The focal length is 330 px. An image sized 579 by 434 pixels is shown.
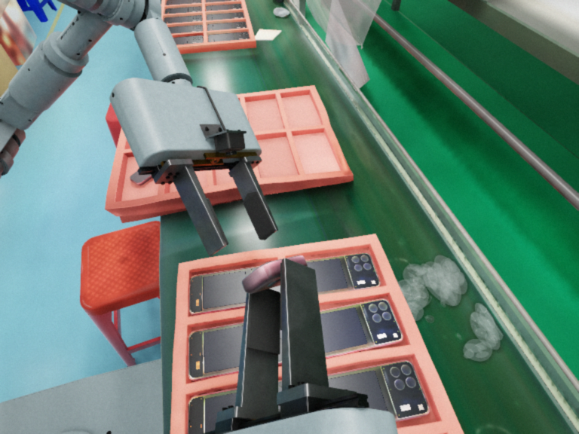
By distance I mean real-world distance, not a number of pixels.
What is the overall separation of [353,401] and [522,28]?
49.7 cm

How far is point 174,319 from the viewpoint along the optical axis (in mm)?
610

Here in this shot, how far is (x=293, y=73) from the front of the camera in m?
1.18

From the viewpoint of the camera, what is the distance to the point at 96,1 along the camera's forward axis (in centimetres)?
34.8

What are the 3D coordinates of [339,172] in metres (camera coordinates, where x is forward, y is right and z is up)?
(0.778, 0.119, 0.105)

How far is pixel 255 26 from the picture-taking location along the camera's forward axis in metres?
1.44

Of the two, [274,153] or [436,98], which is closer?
[274,153]

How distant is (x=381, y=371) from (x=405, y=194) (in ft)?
1.46

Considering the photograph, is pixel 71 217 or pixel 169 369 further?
pixel 71 217

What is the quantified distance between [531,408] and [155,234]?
1061mm

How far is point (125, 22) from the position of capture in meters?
0.39

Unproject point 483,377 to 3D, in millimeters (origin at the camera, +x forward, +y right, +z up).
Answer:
(547, 324, -268)

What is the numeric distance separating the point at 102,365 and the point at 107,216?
78.5cm

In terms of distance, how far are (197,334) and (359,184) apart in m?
0.52

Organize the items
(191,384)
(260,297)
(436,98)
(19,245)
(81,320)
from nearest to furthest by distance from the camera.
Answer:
1. (260,297)
2. (191,384)
3. (436,98)
4. (81,320)
5. (19,245)

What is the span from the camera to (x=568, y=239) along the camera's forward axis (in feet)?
2.26

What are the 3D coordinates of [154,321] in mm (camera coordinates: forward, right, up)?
(1387, -569, -442)

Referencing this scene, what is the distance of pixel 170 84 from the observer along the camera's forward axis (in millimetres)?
351

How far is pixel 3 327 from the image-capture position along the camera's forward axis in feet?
4.50

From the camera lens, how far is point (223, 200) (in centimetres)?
75.2

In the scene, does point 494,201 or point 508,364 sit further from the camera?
point 494,201

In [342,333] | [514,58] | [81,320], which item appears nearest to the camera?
[342,333]

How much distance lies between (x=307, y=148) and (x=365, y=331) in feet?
1.60
